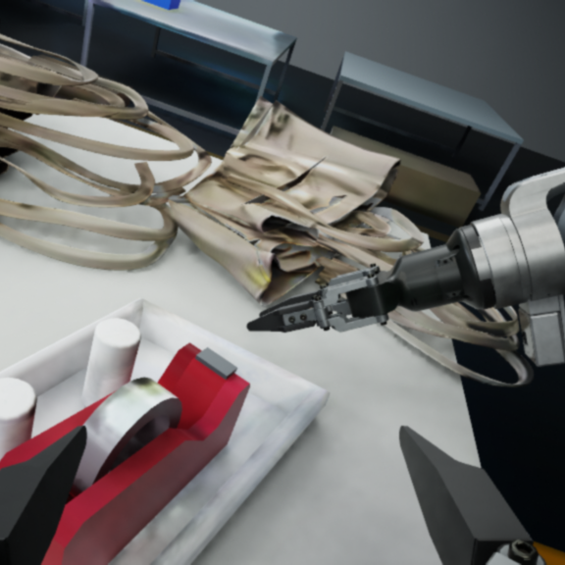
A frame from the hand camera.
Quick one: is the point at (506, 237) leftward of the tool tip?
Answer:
No.
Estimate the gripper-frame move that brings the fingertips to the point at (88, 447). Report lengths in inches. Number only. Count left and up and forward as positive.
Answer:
3.5, -3.4, 4.2
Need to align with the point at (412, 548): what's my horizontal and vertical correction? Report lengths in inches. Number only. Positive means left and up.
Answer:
-5.2, -9.2
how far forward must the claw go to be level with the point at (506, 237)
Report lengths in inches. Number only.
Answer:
9.4
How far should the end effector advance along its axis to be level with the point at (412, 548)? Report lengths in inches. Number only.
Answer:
7.3
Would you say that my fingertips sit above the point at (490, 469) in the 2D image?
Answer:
Yes.
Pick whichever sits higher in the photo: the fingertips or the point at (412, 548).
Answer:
The fingertips.
